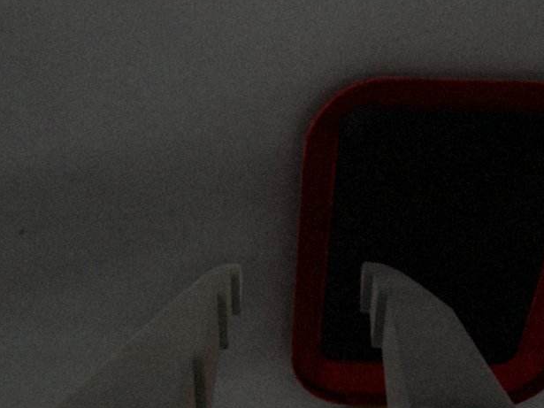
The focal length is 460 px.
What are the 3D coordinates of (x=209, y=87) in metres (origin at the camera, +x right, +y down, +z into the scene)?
(-0.017, -0.032, 0.125)

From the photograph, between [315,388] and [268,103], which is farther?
[315,388]

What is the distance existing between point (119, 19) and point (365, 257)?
0.320ft

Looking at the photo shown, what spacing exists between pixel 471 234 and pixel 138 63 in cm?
10.9

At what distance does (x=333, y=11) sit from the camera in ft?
0.387

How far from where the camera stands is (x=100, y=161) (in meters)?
0.134

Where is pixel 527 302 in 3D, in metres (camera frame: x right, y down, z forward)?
(0.083, 0.032, 0.150)

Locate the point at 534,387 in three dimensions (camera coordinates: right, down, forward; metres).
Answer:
(0.088, 0.062, 0.155)

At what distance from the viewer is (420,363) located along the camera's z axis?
2.68 inches

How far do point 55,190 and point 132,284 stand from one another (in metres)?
0.038

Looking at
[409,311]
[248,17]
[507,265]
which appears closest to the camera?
[409,311]

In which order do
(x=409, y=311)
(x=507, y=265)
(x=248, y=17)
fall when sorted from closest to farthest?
1. (x=409, y=311)
2. (x=248, y=17)
3. (x=507, y=265)

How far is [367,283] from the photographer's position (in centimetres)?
10.0

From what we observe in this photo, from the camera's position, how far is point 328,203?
0.450 ft

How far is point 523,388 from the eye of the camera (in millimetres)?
157

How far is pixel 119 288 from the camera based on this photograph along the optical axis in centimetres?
15.1

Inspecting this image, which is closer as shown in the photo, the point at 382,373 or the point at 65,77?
the point at 65,77

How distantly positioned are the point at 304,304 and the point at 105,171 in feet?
0.244

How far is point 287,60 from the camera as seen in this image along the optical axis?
123mm

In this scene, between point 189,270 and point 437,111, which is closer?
point 437,111

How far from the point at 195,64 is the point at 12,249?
8.4cm

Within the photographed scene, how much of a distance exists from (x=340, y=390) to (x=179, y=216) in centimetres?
8.3

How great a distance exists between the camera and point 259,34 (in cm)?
12.0
